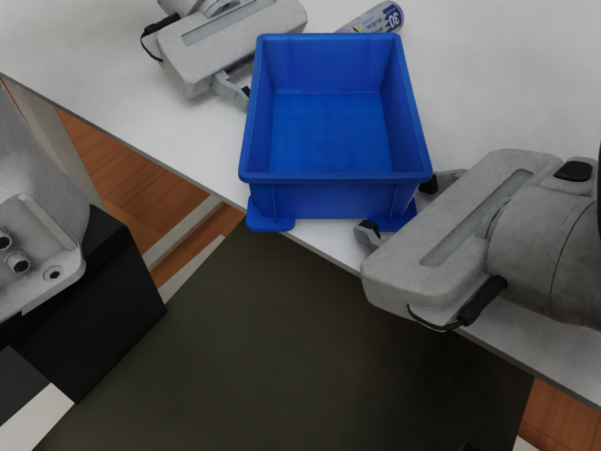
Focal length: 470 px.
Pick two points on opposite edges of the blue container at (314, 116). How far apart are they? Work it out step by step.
Actual size ≈ 16.2 cm
Edges: (244, 132), (423, 132)
Size in the image = 423 − 244 = 179 px
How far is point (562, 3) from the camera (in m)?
0.728
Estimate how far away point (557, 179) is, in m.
0.347
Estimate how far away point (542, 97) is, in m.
0.574
